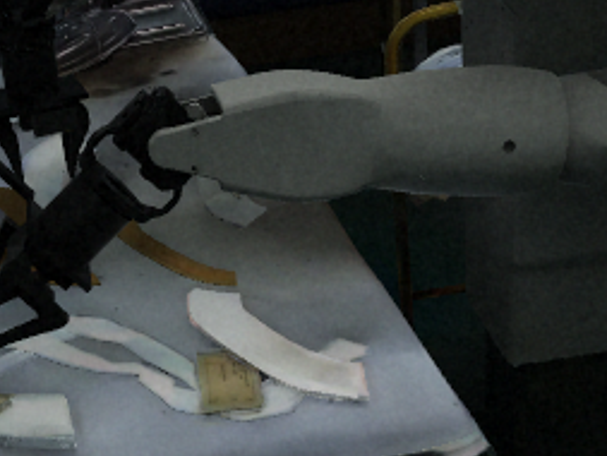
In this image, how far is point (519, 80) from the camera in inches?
45.81

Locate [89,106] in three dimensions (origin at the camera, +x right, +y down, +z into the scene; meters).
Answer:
(-0.286, -0.162, 1.930)

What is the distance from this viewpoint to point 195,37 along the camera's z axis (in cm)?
212.9

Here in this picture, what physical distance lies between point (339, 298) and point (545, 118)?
35.3cm

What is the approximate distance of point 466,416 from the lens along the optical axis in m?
1.239

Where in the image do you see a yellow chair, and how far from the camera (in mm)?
(404, 272), 2697 mm

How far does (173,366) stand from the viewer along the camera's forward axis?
1.331m

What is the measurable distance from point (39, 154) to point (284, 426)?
0.657 meters

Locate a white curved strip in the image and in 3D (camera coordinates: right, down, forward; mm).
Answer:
(231,332), at (-68, 99, 1369)

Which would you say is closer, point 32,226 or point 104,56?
point 32,226

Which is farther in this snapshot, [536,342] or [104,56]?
[104,56]

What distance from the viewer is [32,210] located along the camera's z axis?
1.171 m

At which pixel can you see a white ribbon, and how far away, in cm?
(123,334), 138.6 cm

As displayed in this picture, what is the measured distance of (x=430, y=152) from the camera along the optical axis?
1.142 meters

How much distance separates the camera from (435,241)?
3260 millimetres

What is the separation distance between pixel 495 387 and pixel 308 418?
47.4cm

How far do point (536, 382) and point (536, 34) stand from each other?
409mm

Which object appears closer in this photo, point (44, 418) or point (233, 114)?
point (233, 114)

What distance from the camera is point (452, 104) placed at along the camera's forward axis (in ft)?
3.752

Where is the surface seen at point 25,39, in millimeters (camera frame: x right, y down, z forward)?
(-275, -187, 1423)
